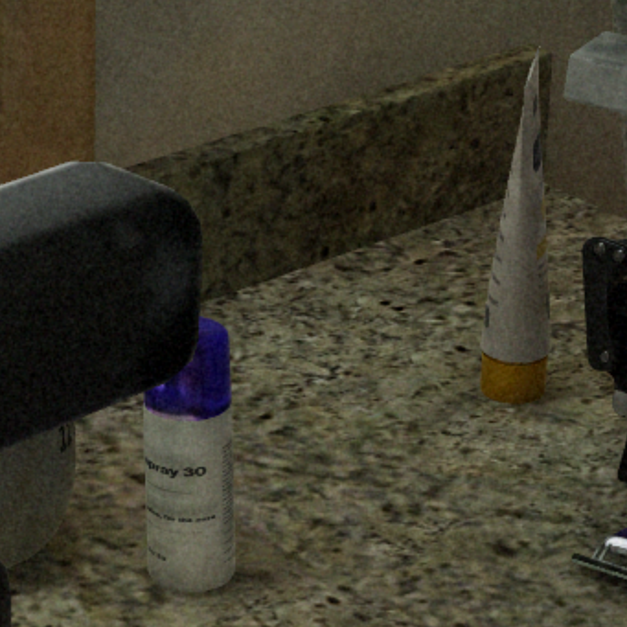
quick q: the small white bottle seen at x=195, y=460 under 0.7 m from the cam?
No
Along the viewing direction, how far away is the spot at x=223, y=488 (metres)? Just the number.
1.49
Length of the straight line joining the spot at x=626, y=535 and the small white bottle seen at x=195, y=460 (metres)? Just the number.
0.19
Tell me the distance from the viewpoint to the spot at x=626, y=535. Answer in metres. Just the number.
1.53
